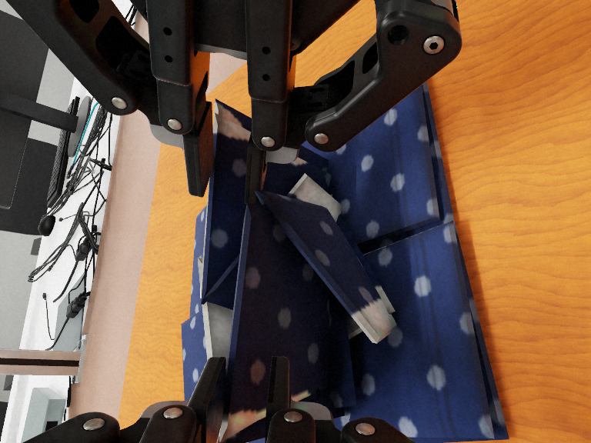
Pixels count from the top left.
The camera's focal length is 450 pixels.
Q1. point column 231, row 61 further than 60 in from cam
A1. nope

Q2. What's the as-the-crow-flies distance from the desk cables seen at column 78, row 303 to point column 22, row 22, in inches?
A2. 39.2

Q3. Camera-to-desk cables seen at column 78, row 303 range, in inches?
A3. 35.1

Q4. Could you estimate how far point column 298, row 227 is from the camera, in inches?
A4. 7.4

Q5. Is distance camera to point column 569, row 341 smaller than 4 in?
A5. nope

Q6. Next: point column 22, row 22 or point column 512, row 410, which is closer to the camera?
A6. point column 512, row 410

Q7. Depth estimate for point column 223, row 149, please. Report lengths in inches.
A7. 8.3

